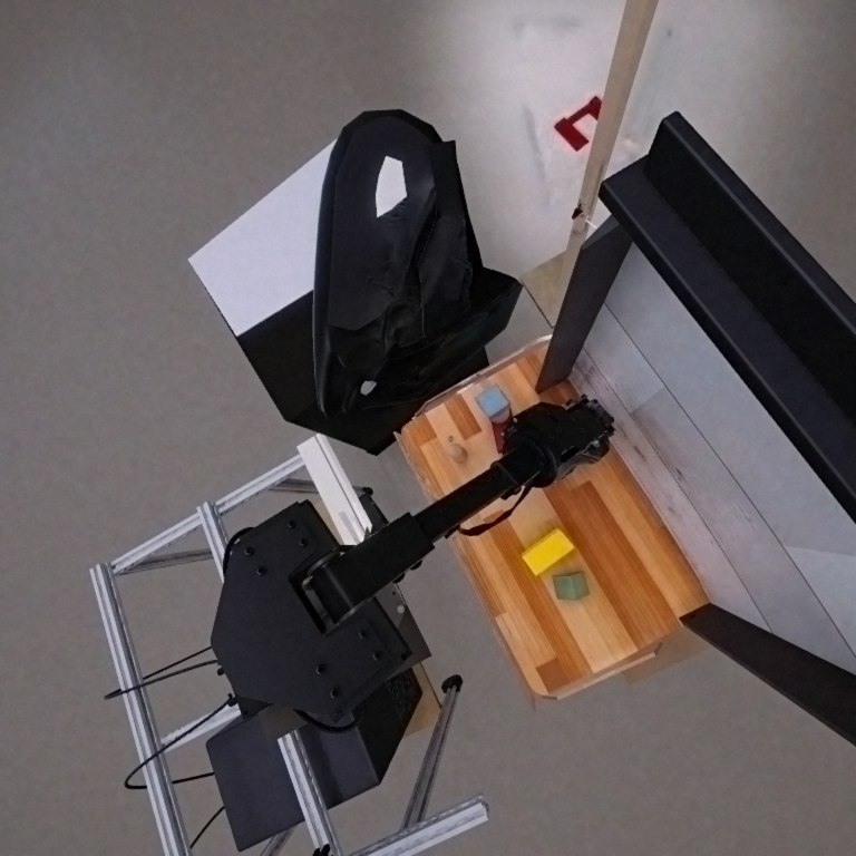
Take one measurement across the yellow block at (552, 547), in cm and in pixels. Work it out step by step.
Physical size: about 6.0 cm
Endpoints: (528, 565), (567, 537)
Size in pixels = sqrt((567 - 528)^2 + (565 - 537)^2) = 48 px
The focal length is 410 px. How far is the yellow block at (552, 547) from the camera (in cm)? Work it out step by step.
Depth = focal length * physical size / size in pixels = 410 * 6.0 / 48 = 51.2 cm
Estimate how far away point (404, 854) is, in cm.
51.8
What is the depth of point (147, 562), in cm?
74.8
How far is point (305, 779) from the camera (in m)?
0.539
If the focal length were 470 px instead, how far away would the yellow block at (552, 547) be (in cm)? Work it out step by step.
Depth = focal length * physical size / size in pixels = 470 * 6.0 / 48 = 58.8 cm
